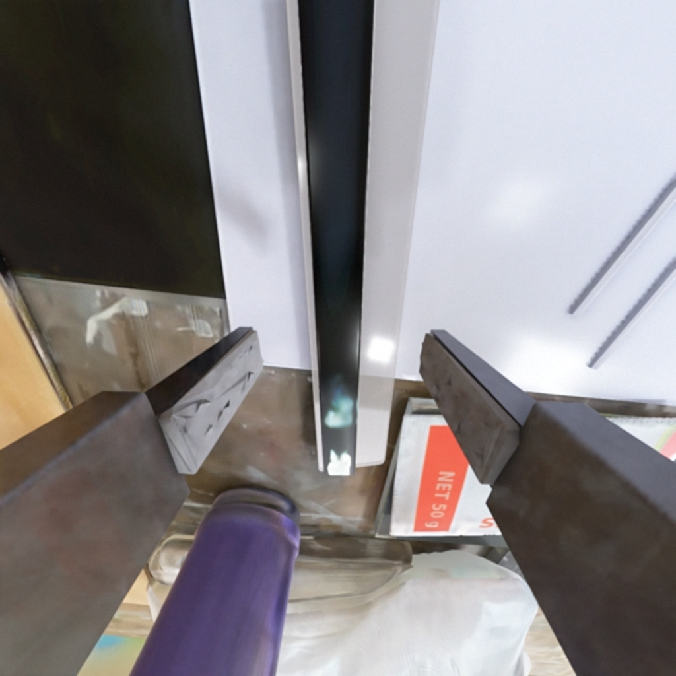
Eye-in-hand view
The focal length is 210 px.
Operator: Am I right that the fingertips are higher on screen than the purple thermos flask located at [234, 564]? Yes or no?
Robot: yes
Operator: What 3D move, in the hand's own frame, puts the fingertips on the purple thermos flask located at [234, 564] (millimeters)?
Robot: 79 mm to the left / 188 mm down / 9 mm forward
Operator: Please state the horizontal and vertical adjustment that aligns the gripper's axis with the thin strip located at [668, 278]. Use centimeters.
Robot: 17.7 cm to the right / 1.5 cm up
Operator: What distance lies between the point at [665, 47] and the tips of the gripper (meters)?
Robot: approximately 0.175 m
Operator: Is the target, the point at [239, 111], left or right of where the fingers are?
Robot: left
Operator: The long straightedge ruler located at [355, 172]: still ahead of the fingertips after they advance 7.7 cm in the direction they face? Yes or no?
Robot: no
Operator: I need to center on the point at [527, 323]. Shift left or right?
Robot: right
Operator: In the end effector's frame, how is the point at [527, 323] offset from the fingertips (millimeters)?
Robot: 114 mm to the right / 13 mm down / 64 mm forward
